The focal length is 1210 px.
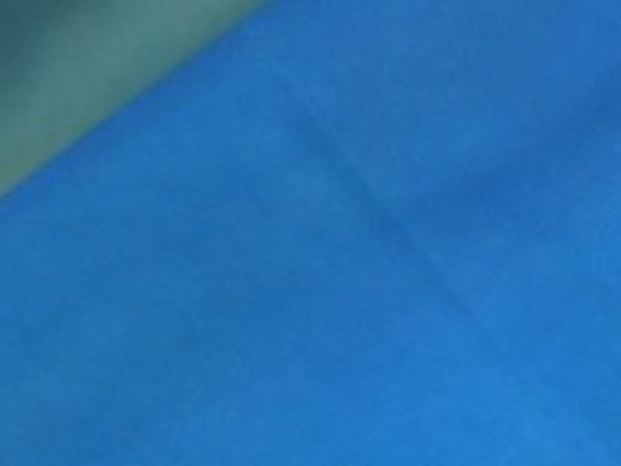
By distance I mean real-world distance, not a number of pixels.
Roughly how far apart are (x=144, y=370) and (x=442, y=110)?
137mm

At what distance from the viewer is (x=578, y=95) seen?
430mm

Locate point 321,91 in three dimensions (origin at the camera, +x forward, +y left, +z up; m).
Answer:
(0.424, -0.004, 0.050)

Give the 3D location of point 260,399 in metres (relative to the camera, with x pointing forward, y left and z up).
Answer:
(0.388, 0.016, -0.053)

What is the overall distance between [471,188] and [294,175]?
60 millimetres

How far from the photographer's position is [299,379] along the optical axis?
0.39m

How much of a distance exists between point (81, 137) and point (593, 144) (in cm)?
17.6

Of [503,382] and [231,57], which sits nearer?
[503,382]

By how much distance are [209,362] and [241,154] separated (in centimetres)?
7.4

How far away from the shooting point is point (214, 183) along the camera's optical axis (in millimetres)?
411

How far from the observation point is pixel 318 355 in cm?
39.4

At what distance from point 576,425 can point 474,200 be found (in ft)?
0.26

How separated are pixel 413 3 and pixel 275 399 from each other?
5.99 inches

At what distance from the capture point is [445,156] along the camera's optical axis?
0.42 m

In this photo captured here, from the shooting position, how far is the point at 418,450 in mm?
386

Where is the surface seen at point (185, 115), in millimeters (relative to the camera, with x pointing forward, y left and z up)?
(418, 43, 41)

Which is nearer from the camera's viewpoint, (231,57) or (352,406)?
(352,406)

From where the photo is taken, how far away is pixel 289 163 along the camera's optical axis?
0.41m

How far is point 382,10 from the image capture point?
17.17 inches

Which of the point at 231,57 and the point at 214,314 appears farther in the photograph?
the point at 231,57

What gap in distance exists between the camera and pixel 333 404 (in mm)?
389
